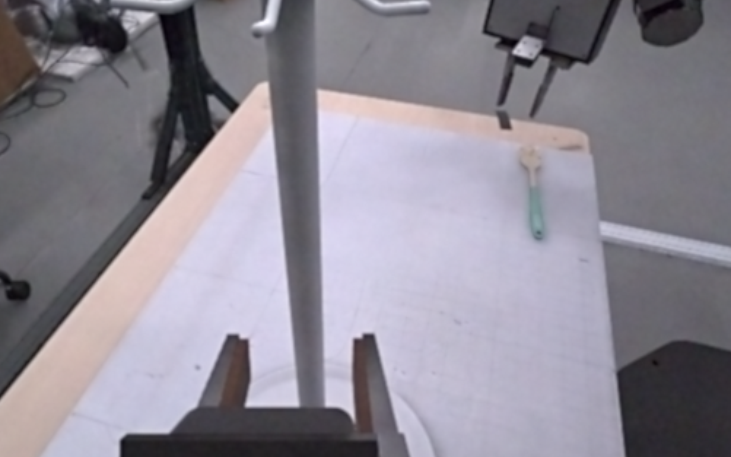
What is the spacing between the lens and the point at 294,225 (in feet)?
0.767

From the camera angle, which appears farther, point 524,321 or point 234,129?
point 234,129

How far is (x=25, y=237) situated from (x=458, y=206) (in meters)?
1.377

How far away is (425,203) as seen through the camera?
0.722 meters

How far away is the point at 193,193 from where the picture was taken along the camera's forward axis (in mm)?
743

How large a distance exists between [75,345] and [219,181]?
311 mm

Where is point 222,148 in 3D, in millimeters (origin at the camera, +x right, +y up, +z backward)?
(-233, 131, -829)

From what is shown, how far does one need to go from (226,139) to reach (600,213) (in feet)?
4.259

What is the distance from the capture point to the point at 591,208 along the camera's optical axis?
734 mm

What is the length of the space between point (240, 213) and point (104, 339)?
0.748 ft

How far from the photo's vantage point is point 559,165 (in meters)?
0.803

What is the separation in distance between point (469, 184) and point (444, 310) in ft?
0.775

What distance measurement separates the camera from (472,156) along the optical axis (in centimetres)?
80.8

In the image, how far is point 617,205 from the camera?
1.744m

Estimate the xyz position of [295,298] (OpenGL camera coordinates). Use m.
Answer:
(-0.037, -0.036, -0.270)

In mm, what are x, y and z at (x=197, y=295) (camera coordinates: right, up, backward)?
(-193, -76, -582)

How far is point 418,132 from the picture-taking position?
85.2 centimetres

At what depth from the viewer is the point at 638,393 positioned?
2.910ft

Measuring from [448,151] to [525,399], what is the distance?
1.364 ft
